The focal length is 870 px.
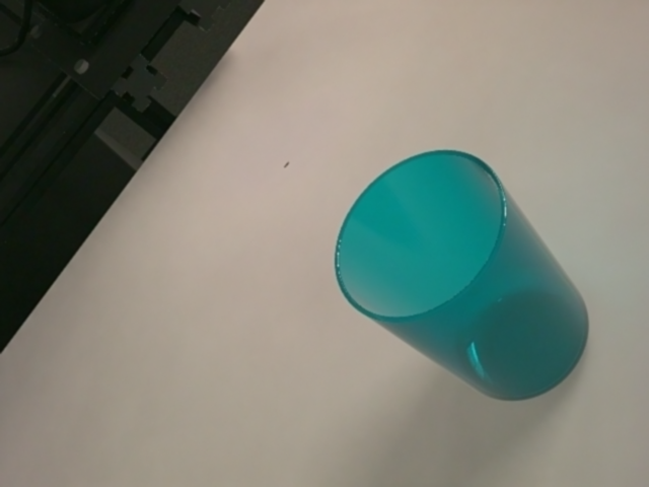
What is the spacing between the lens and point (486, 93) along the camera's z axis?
0.470 meters

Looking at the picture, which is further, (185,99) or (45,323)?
(185,99)

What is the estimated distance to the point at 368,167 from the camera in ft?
1.624

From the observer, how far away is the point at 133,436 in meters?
0.500

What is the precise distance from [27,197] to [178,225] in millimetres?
179

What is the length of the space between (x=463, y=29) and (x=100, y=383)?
305mm

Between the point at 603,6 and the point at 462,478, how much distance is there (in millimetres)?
252

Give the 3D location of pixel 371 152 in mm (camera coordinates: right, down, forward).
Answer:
(27, -52, 499)

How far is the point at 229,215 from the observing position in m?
0.546

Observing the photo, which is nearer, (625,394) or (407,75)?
(625,394)

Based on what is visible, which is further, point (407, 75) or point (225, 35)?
point (225, 35)

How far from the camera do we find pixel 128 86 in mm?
590

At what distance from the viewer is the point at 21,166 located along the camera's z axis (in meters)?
0.670

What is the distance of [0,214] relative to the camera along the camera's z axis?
0.682m

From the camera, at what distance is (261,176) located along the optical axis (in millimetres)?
547

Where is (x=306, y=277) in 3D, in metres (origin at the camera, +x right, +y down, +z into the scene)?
(-0.010, 0.019, 0.482)

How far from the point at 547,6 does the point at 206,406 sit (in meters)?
0.287

